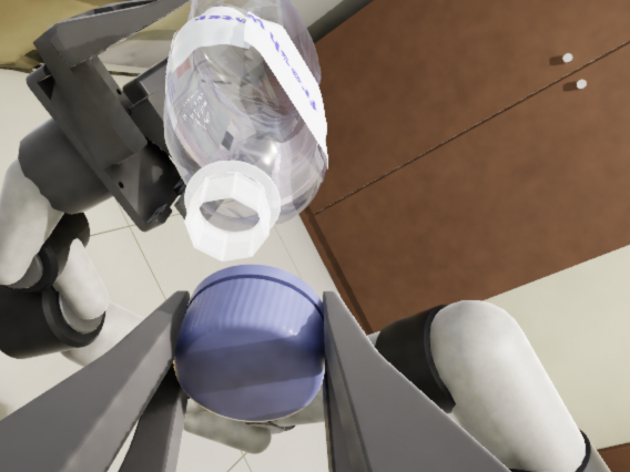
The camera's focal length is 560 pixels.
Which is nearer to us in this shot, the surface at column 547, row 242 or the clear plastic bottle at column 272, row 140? The closer one is the clear plastic bottle at column 272, row 140.
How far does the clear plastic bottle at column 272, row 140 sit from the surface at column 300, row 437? Best guess: 142 cm.
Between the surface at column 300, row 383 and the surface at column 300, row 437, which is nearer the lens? The surface at column 300, row 383 is closer to the camera.
